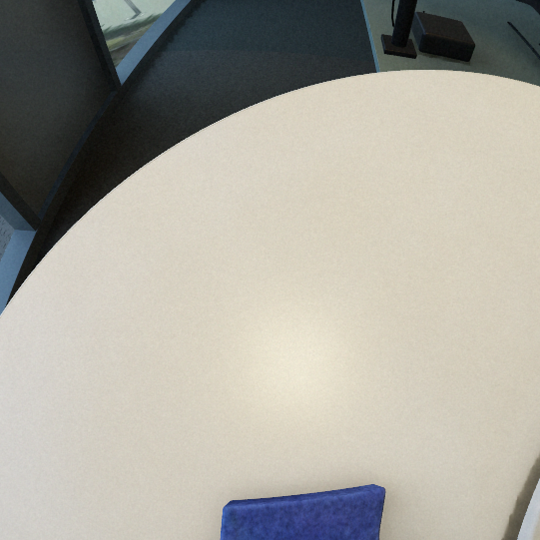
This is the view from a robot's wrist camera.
**Along the viewing direction, how far away is point (x=185, y=490), in meters?**
about 0.142 metres

**From the viewpoint of this shot, is point (x=268, y=274) under 0.1 metres away? Return a boolean.**
false

**Distance of point (x=501, y=245) from the lens, in meters?**
about 0.191 metres

**Which is the far one, point (x=98, y=498) or point (x=128, y=195)?**
point (x=128, y=195)

**what is distance of point (x=191, y=244) to the camera
I need it in meters.**
about 0.198 metres

**camera to point (x=310, y=293) distance pls
I need it in meters.**
about 0.182 metres

